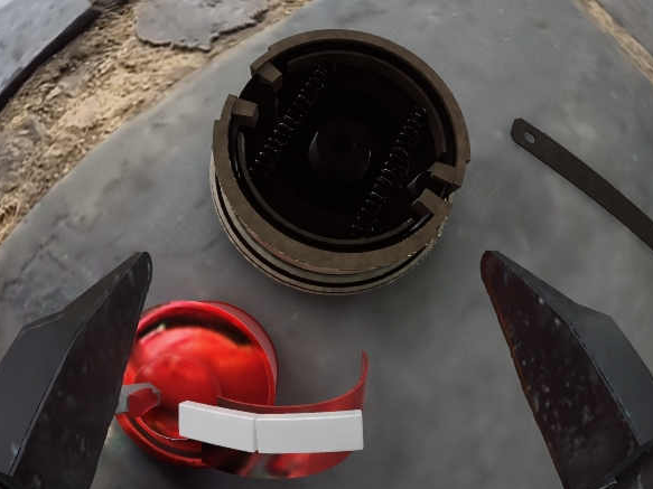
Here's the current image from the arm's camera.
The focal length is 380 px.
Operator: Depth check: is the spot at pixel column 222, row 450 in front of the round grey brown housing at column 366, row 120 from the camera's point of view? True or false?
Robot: true
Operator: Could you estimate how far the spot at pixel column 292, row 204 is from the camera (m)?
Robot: 0.182 metres
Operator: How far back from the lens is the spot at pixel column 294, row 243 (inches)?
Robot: 6.5 inches
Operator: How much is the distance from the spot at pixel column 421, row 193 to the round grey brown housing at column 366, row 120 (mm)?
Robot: 71 millimetres
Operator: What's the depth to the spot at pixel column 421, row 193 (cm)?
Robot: 17.9 centimetres
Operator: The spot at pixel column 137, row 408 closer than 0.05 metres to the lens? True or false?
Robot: false
